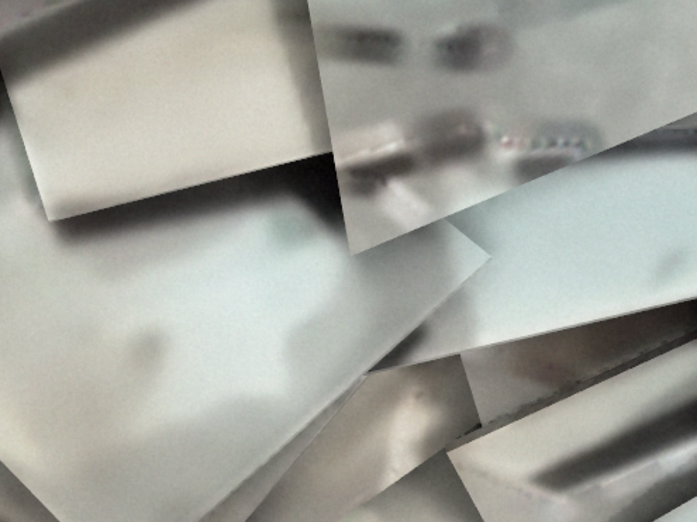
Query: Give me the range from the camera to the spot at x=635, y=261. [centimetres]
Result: About 51.4 centimeters
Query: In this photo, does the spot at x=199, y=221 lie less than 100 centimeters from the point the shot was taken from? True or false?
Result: True
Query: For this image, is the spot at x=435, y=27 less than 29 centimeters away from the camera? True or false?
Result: False
